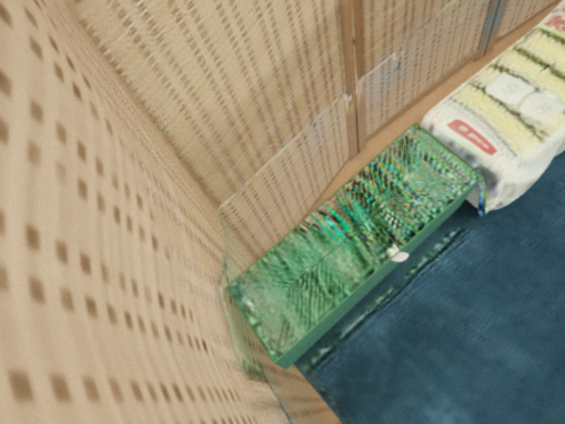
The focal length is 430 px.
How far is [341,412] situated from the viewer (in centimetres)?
41.1

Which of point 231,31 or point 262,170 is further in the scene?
point 262,170

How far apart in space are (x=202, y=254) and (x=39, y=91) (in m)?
0.214

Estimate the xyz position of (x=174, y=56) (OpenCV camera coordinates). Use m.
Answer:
(-0.141, -0.203, 0.570)

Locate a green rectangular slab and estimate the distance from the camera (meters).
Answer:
(320, 332), 0.406 meters

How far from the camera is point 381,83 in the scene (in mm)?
1164

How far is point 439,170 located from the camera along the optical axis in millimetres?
404

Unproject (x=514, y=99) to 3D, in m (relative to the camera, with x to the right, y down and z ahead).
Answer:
(0.222, -0.108, 0.431)

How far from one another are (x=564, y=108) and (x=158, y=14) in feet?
1.454

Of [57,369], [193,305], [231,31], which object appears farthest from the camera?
[231,31]

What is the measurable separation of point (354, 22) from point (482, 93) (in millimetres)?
556

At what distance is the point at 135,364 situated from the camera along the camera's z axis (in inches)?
7.84

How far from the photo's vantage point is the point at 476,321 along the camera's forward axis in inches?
16.61

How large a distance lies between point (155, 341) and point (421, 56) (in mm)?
1165

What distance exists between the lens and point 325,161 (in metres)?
1.181

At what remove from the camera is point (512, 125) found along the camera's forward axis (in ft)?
1.388

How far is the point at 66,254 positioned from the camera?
18.3cm

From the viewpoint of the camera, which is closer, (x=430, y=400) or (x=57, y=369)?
(x=57, y=369)
